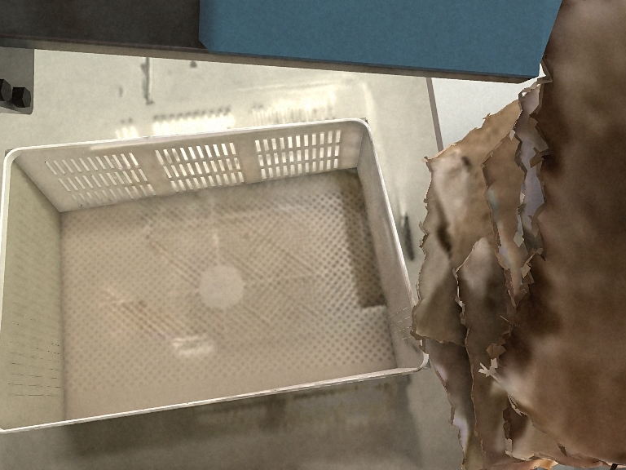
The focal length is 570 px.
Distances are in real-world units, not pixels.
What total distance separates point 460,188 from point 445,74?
162 millimetres

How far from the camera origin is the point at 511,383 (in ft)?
0.39

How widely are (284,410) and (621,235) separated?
0.90 m

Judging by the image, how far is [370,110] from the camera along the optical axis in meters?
1.14

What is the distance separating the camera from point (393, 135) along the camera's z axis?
1122 millimetres

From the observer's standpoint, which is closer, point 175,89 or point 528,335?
point 528,335

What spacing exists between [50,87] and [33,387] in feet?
2.02

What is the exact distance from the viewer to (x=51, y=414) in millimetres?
917

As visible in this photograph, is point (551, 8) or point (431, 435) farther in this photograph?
point (431, 435)

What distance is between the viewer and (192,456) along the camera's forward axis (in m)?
0.93

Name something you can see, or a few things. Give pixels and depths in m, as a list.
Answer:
- plastic basket [165,333]: 0.995 m

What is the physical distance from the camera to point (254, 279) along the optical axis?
40.32 inches

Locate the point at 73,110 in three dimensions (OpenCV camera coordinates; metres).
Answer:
(-0.480, -0.250, 1.150)

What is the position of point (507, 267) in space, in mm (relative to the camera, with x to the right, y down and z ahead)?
(63, 10, 182)

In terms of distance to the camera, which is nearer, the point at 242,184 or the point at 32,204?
the point at 32,204

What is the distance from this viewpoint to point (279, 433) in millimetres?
941

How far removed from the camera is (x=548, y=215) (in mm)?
109

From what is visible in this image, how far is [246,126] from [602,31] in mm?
1068
